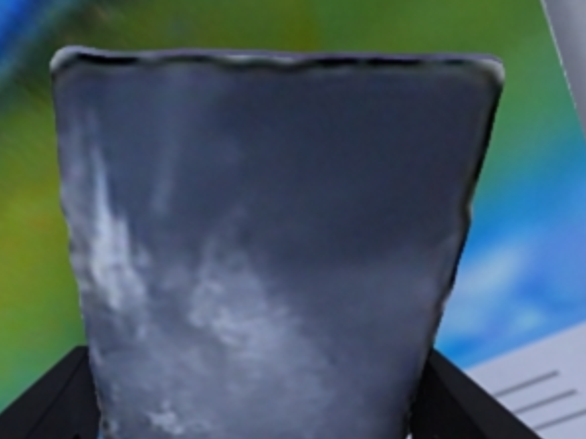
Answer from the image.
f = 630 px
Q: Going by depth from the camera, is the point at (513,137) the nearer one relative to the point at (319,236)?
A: nope
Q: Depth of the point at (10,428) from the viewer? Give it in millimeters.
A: 76 millimeters
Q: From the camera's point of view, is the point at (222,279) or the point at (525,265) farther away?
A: the point at (525,265)
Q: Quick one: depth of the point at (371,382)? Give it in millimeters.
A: 107 millimeters
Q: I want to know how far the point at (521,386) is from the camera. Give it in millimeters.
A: 171 millimeters
